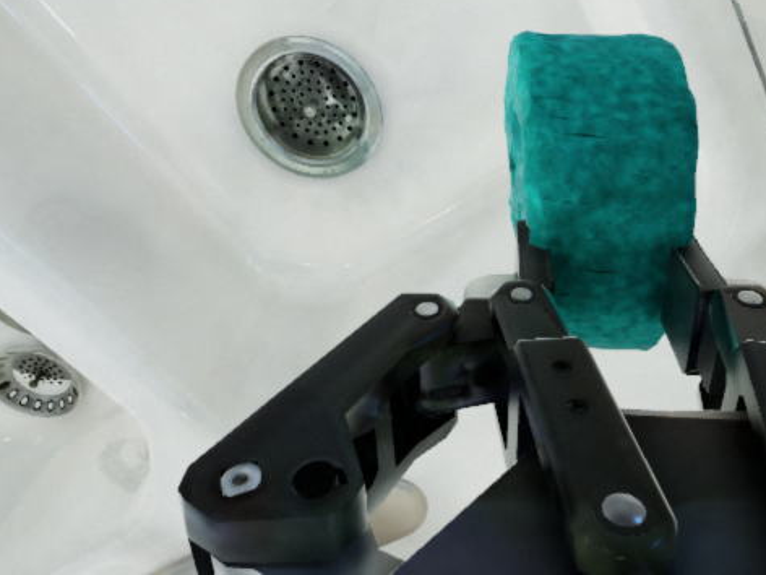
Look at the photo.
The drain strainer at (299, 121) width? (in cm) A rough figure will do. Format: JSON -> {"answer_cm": 9}
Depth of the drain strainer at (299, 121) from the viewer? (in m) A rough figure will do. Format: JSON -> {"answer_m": 0.53}
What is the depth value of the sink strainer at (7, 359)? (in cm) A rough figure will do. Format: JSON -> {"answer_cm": 62}
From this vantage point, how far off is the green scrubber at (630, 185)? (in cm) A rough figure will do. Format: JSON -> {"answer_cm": 15}
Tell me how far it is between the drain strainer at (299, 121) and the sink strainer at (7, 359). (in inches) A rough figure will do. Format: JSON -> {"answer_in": 15}
